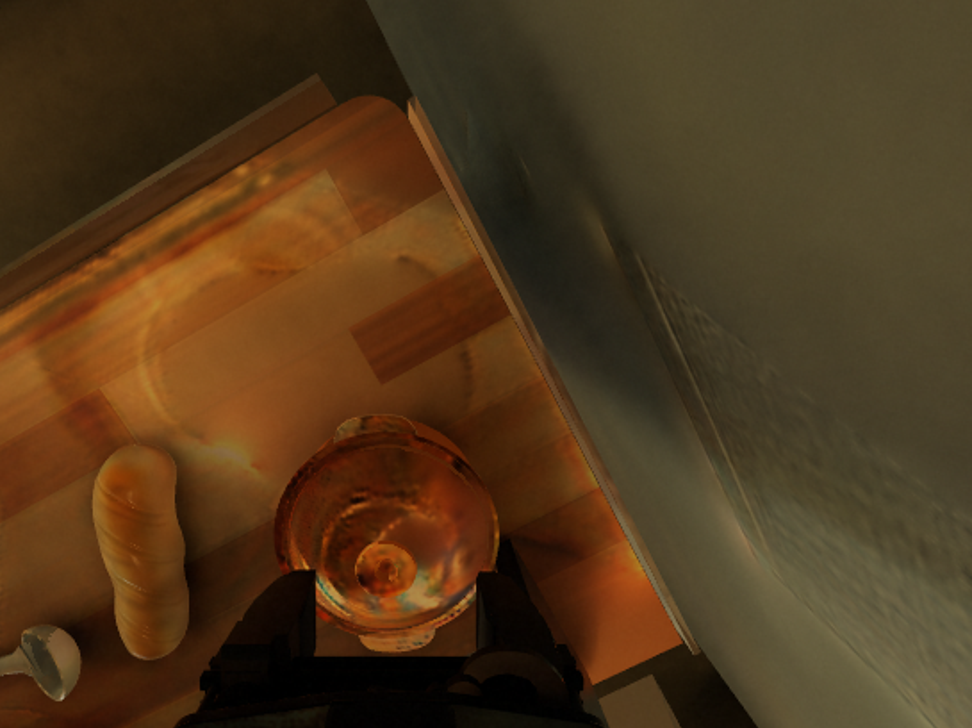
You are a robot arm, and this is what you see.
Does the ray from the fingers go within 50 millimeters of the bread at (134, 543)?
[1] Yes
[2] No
[2] No
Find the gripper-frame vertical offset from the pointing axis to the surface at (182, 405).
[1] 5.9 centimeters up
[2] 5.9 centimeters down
[1] 5.9 centimeters up
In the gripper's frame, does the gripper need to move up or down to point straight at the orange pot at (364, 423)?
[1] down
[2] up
[2] up
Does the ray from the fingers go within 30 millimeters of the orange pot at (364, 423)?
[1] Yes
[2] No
[2] No
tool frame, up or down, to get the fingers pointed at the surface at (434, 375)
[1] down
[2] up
[2] up
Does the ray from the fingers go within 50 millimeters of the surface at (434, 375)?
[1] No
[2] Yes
[1] No
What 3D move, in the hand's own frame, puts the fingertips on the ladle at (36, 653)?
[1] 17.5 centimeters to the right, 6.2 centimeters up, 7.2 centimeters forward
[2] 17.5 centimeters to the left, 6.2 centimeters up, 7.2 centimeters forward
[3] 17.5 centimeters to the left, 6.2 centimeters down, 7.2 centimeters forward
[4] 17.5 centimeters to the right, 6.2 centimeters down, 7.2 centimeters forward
[3] 17.5 centimeters to the left, 6.2 centimeters down, 7.2 centimeters forward
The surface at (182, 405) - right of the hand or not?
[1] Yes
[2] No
[2] No
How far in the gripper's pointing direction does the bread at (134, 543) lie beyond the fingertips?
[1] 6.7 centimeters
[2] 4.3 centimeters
[2] 4.3 centimeters
